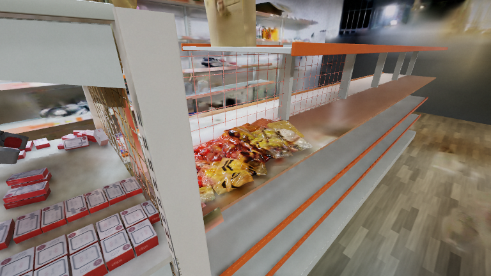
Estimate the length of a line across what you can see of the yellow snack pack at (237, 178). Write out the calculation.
True size ≈ 6.8 cm
Edges: (230, 182), (250, 173)
Apparent size = √((250 - 230)² + (182 - 173)²) = 22 px
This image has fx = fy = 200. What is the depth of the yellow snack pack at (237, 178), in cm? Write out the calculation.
Distance from the camera = focal length · true size / apparent size = 200 · 6.8 / 22 = 61.8 cm
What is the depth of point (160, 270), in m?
0.358
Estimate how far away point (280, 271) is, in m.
1.142
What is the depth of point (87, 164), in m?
0.608
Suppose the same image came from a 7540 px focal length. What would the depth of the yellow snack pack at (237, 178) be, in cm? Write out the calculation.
Distance from the camera = focal length · true size / apparent size = 7540 · 6.8 / 22 = 2330.5 cm
